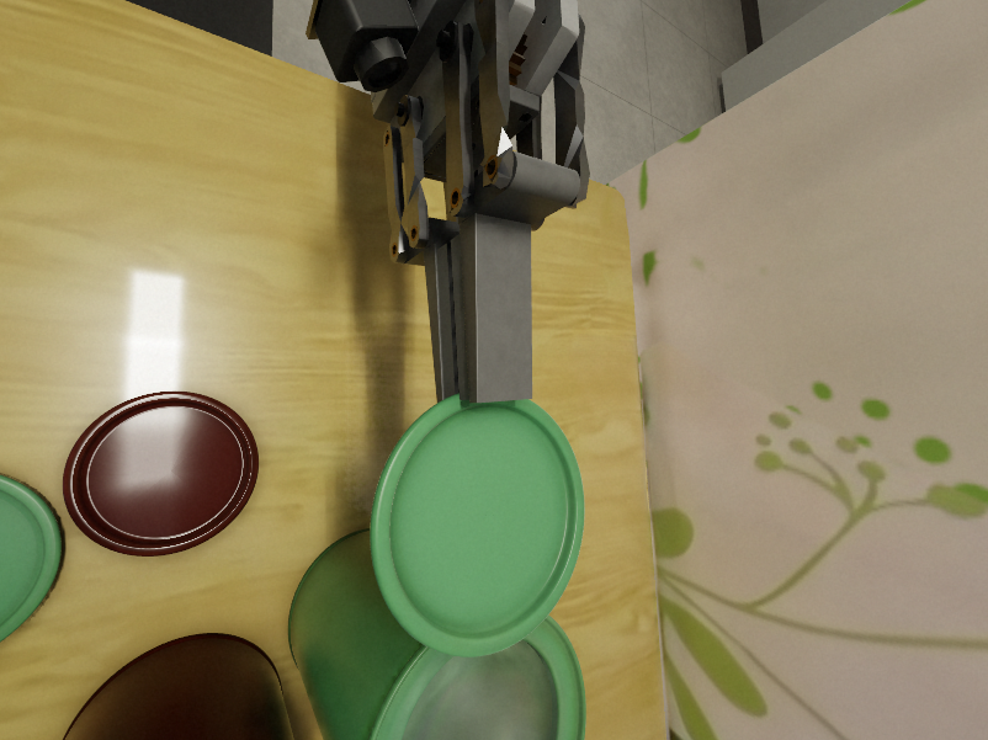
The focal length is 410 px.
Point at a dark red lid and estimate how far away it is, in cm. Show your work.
Pixel: (141, 500)
Endpoints: (160, 391), (160, 555)
Apparent span = 555 - 391 = 164 px
True span ~ 8.7 cm
Distance from the camera = focal length * true span / apparent span = 410 * 8.7 / 164 = 21.7 cm
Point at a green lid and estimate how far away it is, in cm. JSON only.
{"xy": [485, 578], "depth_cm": 14.0}
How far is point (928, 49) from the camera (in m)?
0.266
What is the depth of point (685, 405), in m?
0.397
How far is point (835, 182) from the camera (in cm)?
29.6
